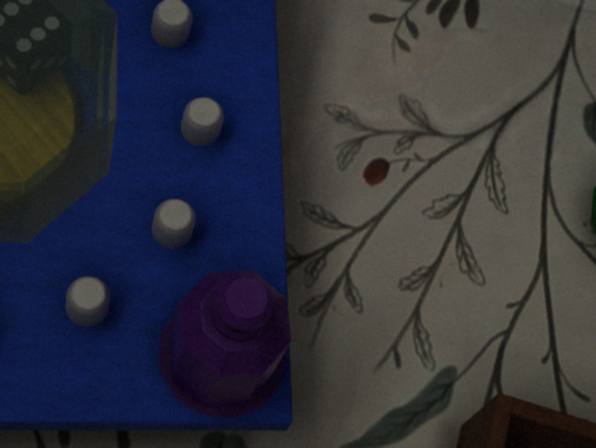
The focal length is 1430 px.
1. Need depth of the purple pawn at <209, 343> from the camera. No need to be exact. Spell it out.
Eleven inches.
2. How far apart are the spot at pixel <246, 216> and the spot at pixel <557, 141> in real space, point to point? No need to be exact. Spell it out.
Four inches.
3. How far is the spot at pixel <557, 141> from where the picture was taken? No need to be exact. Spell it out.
Fifteen inches.
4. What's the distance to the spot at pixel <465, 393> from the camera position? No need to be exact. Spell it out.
Fourteen inches.
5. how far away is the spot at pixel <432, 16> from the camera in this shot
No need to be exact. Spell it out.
Fifteen inches.
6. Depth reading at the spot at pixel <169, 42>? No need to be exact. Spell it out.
Thirteen inches.
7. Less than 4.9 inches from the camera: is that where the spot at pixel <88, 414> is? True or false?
False.
